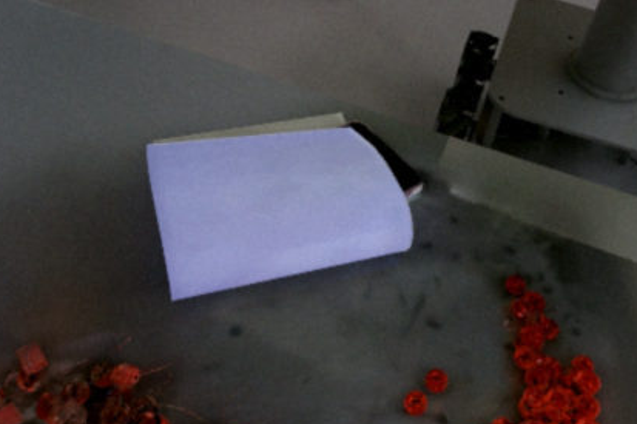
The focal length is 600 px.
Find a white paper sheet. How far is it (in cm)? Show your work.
Pixel: (323, 215)
Opposite edges: (157, 221), (394, 178)
Apparent span = √((394 - 157)² + (221 - 178)²) = 241 px
Real span ≈ 15.0 cm
Distance from the camera = focal length × real span / apparent span = 600 × 15.0 / 241 = 37.3 cm
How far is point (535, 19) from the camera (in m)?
1.478
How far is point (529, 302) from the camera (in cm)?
39.9
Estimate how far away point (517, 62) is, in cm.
134.2
